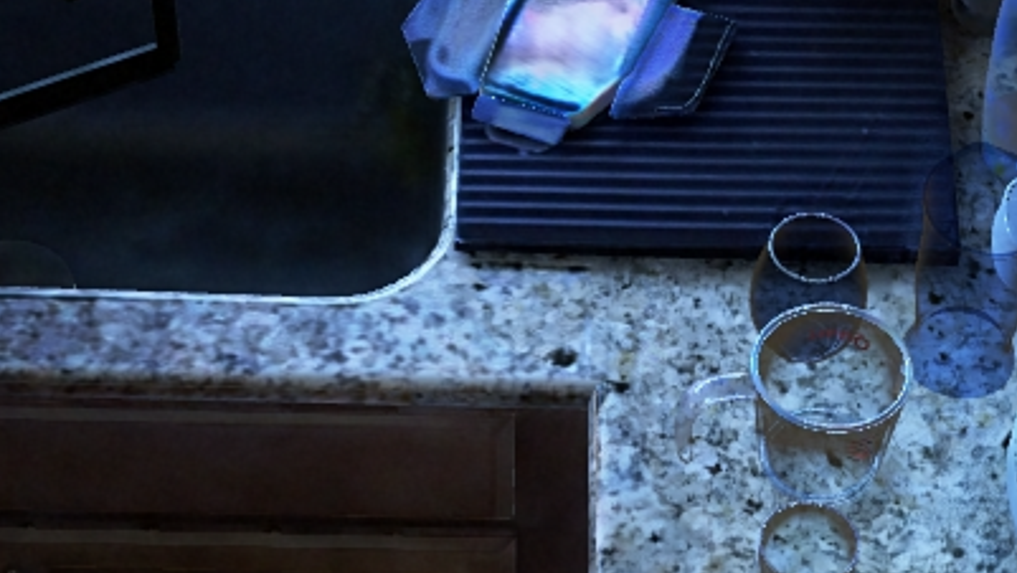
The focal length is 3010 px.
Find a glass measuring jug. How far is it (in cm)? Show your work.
Position in the image: (840, 381)
Edge pixels: (766, 478), (827, 304)
Size in the image = sqrt((827 - 766)**2 + (478 - 304)**2) = 184 px
True size ~ 13.8 cm
Depth = focal length * true size / size in the image = 3010 * 13.8 / 184 = 225.8 cm
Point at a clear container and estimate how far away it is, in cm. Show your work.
Position in the image: (952, 338)
Edge pixels: (936, 392), (1003, 149)
Size in the image = sqrt((1003 - 936)**2 + (392 - 149)**2) = 252 px
True size ~ 19.9 cm
Depth = focal length * true size / size in the image = 3010 * 19.9 / 252 = 237.7 cm
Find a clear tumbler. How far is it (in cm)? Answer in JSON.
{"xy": [828, 551], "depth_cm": 217.7}
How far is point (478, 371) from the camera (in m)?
2.263
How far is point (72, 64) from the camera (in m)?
2.617
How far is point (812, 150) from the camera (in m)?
2.413
